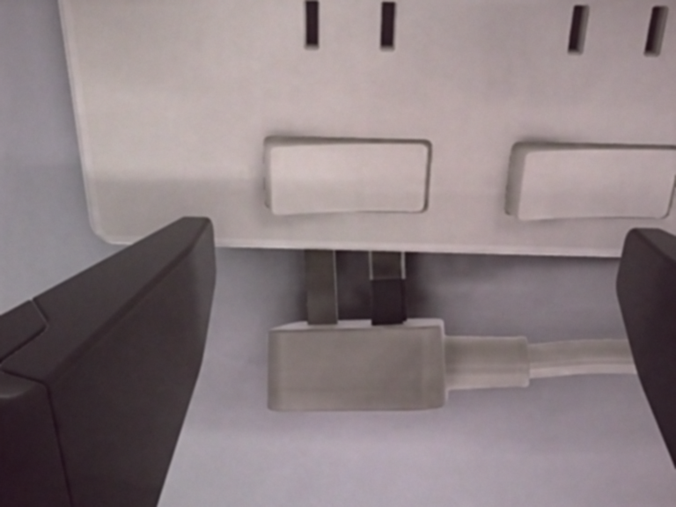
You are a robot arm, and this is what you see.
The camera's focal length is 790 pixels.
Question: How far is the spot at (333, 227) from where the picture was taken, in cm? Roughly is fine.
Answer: 15 cm

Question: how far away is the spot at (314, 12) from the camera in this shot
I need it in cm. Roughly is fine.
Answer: 13 cm

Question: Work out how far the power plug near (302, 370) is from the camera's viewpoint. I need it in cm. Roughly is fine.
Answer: 15 cm

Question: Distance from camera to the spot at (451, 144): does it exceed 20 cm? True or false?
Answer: false

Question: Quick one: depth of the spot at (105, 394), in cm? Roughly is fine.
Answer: 8 cm

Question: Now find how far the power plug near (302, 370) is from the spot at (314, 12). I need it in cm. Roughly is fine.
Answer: 7 cm

